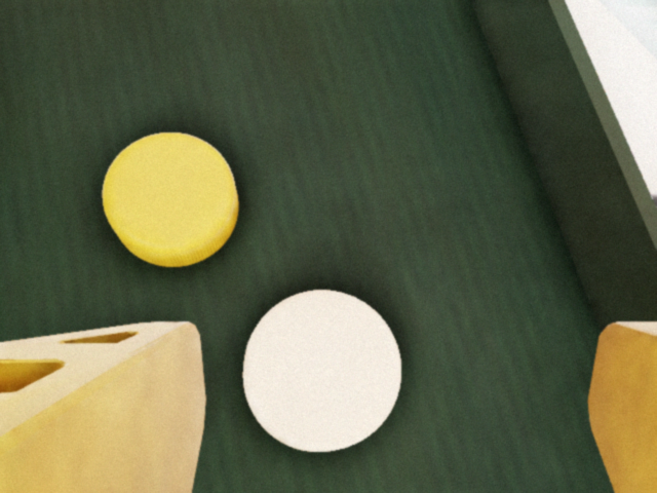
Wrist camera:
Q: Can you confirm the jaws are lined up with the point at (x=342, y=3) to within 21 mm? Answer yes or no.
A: no
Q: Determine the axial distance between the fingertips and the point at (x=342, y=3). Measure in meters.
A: 0.123 m
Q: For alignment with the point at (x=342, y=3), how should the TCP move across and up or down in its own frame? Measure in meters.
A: left 0.004 m, then up 0.038 m
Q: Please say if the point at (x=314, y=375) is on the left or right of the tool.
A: left
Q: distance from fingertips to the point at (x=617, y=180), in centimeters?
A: 8.4 cm
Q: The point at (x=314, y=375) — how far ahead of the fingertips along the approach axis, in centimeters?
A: 4.4 cm
